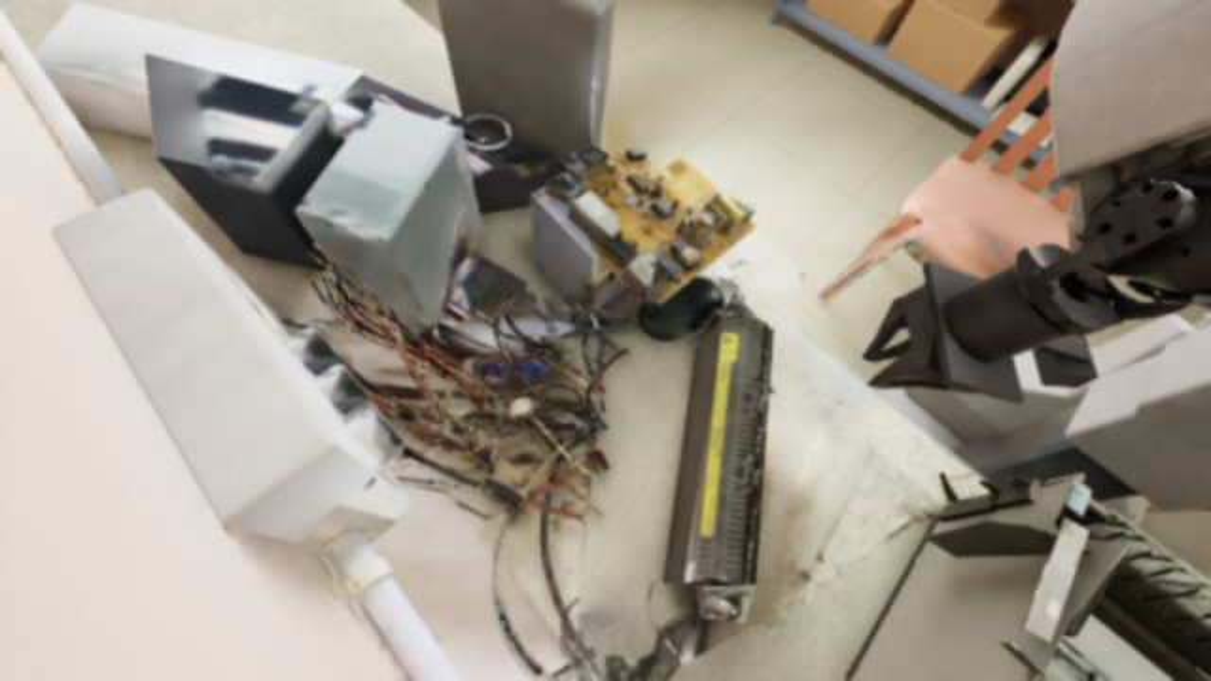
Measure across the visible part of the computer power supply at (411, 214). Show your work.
Real size ≈ 17.2 cm
Edge pixels: (330, 162), (474, 254)
Size in pixels = √((474 − 330)² + (254 − 162)²) = 171 px
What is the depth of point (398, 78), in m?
0.710
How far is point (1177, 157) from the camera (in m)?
0.290
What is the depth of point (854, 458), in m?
0.490
